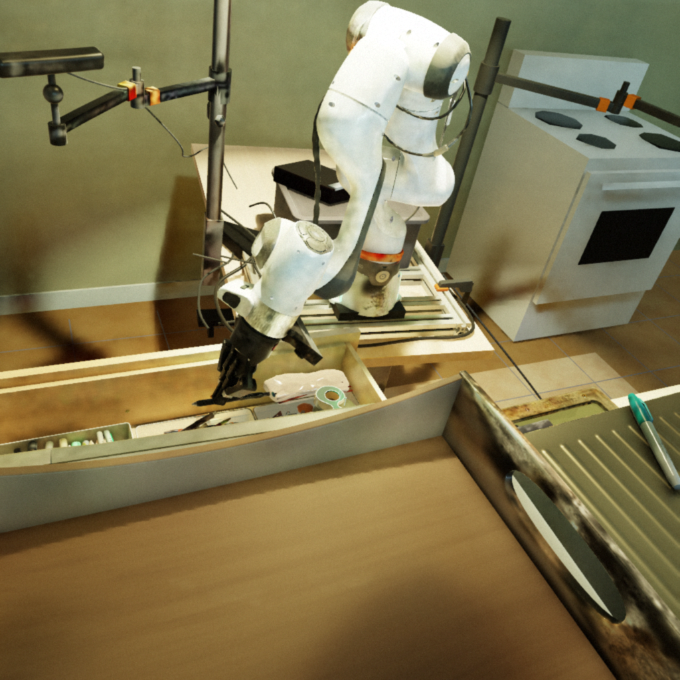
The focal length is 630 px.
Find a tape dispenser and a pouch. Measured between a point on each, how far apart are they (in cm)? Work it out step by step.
Tape dispenser: at (331, 394), depth ≈ 132.8 cm
Pouch: at (303, 387), depth ≈ 132.5 cm
Offset across the image ≈ 5.9 cm
Depth offset = 132.8 − 132.5 = 0.3 cm
Total distance = √(offset across the image² + depth offset²) = √(5.9² + 0.3²) = 5.9 cm
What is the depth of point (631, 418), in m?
0.811
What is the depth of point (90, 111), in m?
1.127
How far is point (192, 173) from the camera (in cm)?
254.7
